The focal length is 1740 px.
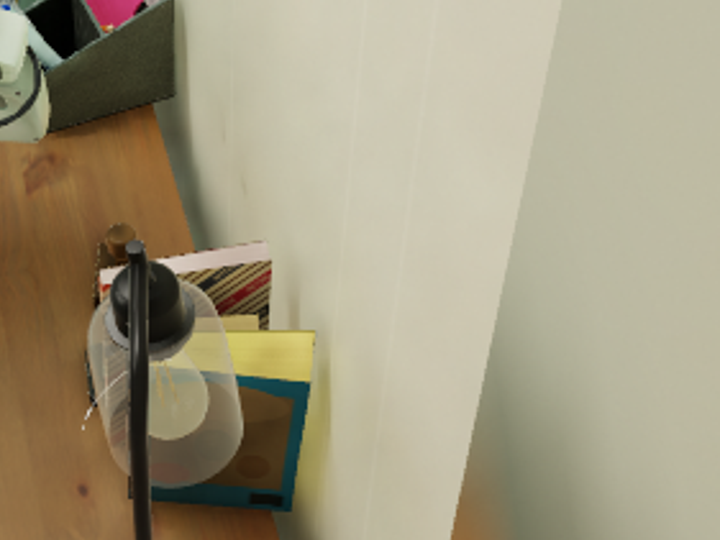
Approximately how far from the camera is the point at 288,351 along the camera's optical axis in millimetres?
1250

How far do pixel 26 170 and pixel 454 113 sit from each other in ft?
2.784

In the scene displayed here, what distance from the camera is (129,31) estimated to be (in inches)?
63.20

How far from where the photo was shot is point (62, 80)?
1611 mm

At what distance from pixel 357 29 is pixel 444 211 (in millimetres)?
159

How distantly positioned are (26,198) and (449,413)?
74.9 cm

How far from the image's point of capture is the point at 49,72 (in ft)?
5.236

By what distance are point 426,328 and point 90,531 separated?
50.7cm

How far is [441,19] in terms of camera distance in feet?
2.785

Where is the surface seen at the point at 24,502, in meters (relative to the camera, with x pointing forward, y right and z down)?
(1.390, -0.271, 0.189)

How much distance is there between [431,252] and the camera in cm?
93.8

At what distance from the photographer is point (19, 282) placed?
1536mm

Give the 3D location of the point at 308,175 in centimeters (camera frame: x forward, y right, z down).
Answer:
(120.5, -3.5, -6.6)

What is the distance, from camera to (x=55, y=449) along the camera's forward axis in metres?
1.426
